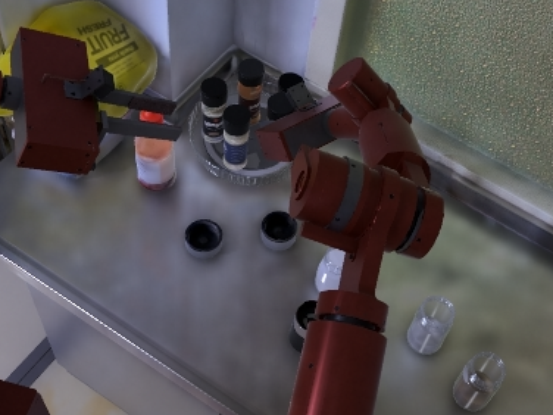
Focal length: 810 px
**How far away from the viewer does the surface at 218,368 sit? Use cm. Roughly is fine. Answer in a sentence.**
The z-distance from the camera to the surface at 218,368 is 111 cm.

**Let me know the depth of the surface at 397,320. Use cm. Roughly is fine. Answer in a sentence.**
The camera is separated from the surface at 397,320 by 116 cm.

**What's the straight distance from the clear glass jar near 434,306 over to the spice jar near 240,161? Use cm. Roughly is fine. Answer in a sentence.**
The estimated distance from the spice jar near 240,161 to the clear glass jar near 434,306 is 37 cm.

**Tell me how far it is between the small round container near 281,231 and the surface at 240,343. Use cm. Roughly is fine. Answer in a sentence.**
The distance of the small round container near 281,231 from the surface at 240,343 is about 19 cm.

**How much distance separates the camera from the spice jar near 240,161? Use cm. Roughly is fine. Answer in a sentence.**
The spice jar near 240,161 lies at roughly 126 cm from the camera.

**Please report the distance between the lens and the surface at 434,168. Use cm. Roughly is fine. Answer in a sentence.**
The camera sees the surface at 434,168 at a depth of 127 cm.

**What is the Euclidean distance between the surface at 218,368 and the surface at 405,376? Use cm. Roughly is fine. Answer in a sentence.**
Taking depth into account, the surface at 218,368 and the surface at 405,376 are 26 cm apart.

